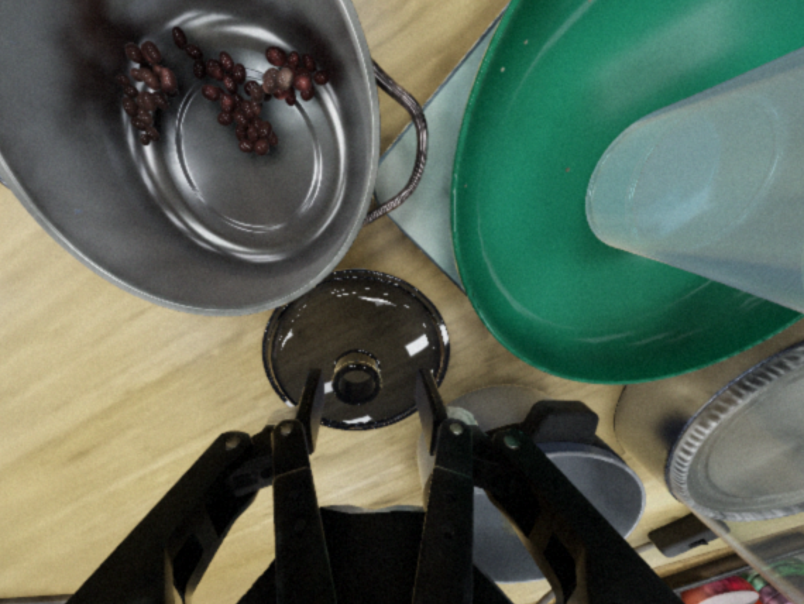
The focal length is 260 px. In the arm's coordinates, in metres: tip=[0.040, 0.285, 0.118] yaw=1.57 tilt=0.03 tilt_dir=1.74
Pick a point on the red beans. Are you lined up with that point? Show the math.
Red beans: at (256, 131)
Where the gripper would land: (368, 352)
Gap right in the image ≈ -0.051 m
Gap up in the image ≈ 0.122 m
Image right, in the arm's axes = (cos(yaw), sin(yaw)) = (cos(1.57), sin(1.57)) = (0.001, 1.000)
Image up, in the arm's axes = (-sin(yaw), cos(yaw)) = (-1.000, 0.001)
Move = gap right · image right + gap up · image up = -0.051 · (0.001, 1.000) + 0.122 · (-1.000, 0.001) = (-0.122, -0.051) m
Goal = tip + move = (0.040, 0.285) + (-0.122, -0.051) = (-0.082, 0.234) m
Length of the move = √((-0.122)² + (-0.051)²) = 0.132 m
Lined up (within 0.02 m)? 0.132 ≥ 0.02, so no
